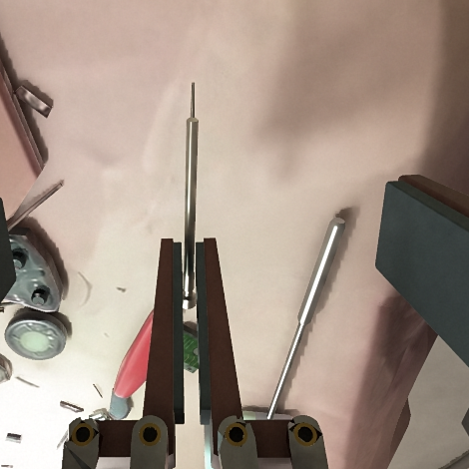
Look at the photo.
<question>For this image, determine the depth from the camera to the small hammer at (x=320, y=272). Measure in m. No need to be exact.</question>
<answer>Approximately 0.23 meters</answer>
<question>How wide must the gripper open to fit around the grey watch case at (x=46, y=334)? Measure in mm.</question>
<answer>Approximately 32 millimeters</answer>
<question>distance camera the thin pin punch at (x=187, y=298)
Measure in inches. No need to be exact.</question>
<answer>Approximately 7 inches</answer>
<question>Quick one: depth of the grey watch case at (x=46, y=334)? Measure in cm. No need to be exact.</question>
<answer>Approximately 25 centimeters</answer>
